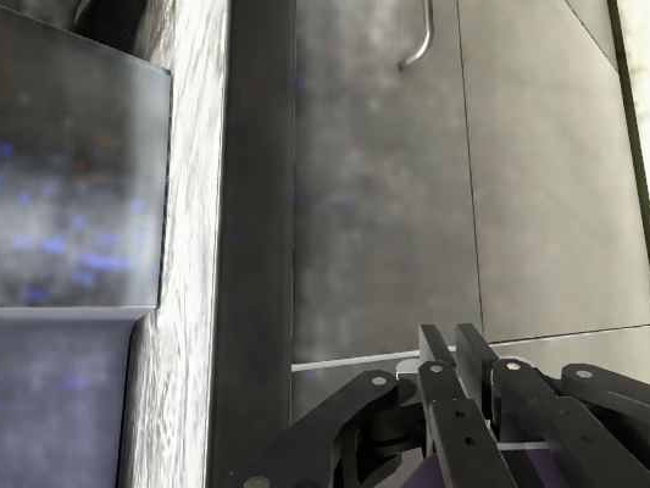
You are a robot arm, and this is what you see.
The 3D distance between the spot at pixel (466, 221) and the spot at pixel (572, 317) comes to 8 inches.
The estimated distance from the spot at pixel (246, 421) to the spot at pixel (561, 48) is 24 inches.
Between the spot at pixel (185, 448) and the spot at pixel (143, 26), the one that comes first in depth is the spot at pixel (185, 448).
